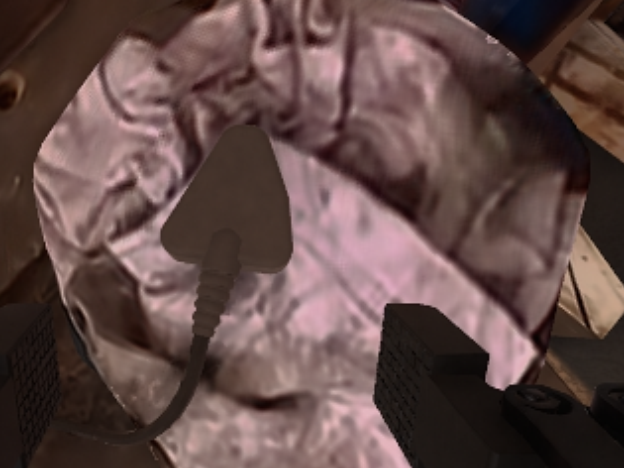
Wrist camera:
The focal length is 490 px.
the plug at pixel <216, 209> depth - 5.0 inches
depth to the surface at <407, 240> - 5.6 inches
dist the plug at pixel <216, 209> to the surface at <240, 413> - 2.5 inches
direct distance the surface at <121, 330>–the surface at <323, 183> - 3.0 inches
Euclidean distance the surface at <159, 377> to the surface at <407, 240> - 3.4 inches
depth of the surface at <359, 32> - 5.8 inches
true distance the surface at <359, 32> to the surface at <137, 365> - 4.7 inches
